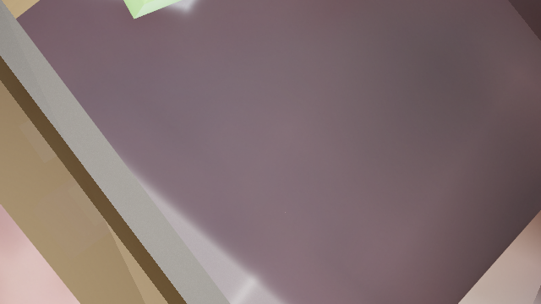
Q1. Find the distance between the spot at pixel (22, 241) and the camera.
(1) 148.6 cm (2) 79.0 cm (3) 42.0 cm
A1. 3

Q2. Range to the spot at pixel (44, 295)?
(1) 64.8 cm (2) 26.9 cm (3) 41.7 cm
A2. 3

Q3. Would you say the spot at pixel (21, 282) sits under 80 cm away from the camera?
(1) Yes (2) No
A3. 1

Q4. Need depth of the spot at pixel (139, 10) from the camera.
(1) 22.2 cm (2) 180.6 cm (3) 44.6 cm (4) 89.8 cm
A4. 3

Q5. Let me know the depth of the spot at pixel (40, 290).
(1) 41.7 cm (2) 76.2 cm
A5. 1

Q6. Give me the range from the camera to the spot at pixel (35, 252).
(1) 22.8 cm (2) 42.0 cm
A6. 2

